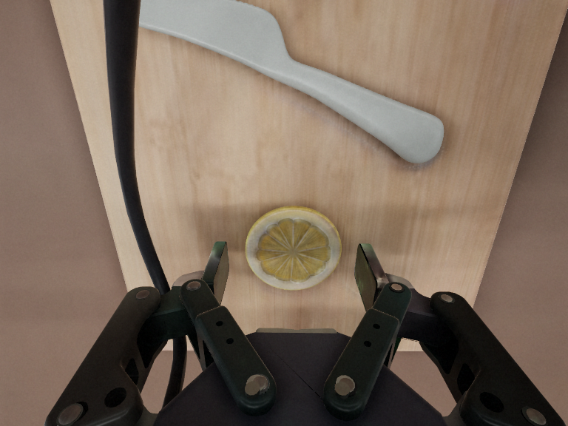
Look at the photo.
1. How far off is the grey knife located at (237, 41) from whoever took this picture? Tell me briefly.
The grey knife located at (237, 41) is at a depth of 144mm.
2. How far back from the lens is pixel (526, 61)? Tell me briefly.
The range from the camera to pixel (526, 61) is 150mm.
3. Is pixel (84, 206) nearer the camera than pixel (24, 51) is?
no
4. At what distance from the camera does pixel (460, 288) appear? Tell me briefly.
Looking through the camera, pixel (460, 288) is about 208mm away.
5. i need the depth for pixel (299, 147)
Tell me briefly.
The distance between the lens and pixel (299, 147) is 168mm.
